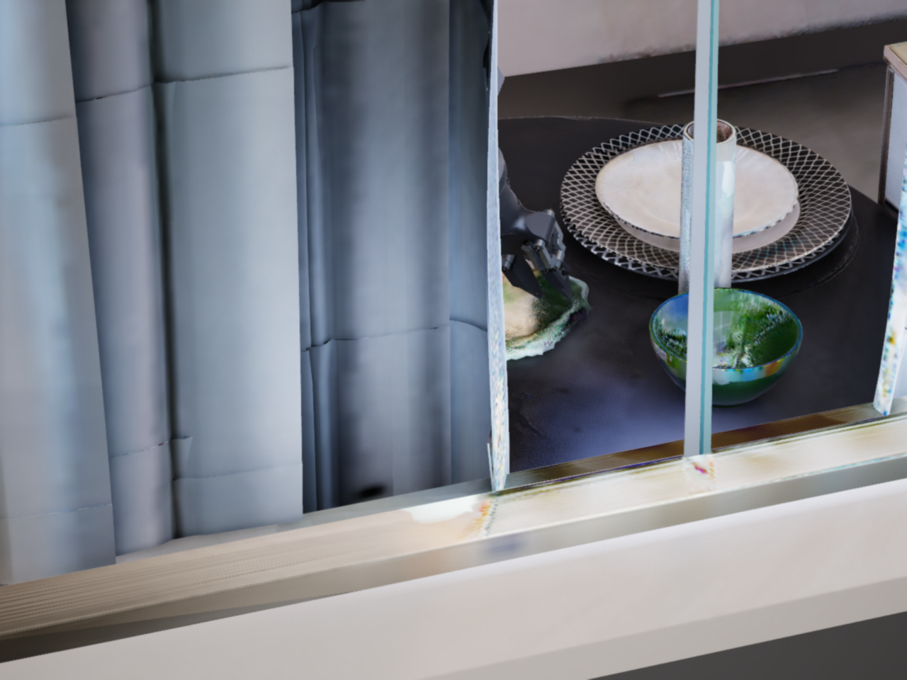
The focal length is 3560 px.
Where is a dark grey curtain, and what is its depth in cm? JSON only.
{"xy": [392, 108], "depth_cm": 271.0}
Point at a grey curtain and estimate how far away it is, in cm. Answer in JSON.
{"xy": [248, 404], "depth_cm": 270.8}
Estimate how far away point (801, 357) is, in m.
3.196
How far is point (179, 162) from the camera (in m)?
2.585
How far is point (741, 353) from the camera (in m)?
3.169
